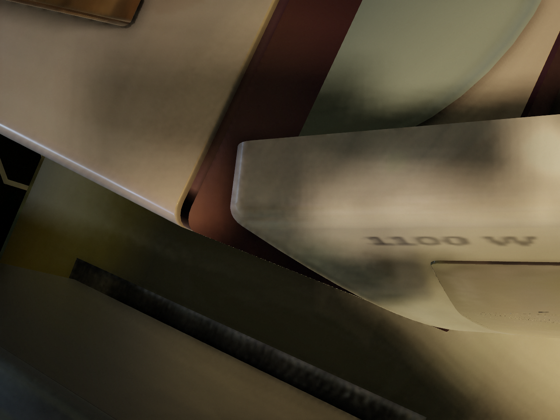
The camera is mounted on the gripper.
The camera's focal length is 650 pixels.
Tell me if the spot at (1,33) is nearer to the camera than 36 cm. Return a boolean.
True
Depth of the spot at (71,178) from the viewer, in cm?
64.4
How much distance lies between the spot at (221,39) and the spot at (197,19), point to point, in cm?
1.2
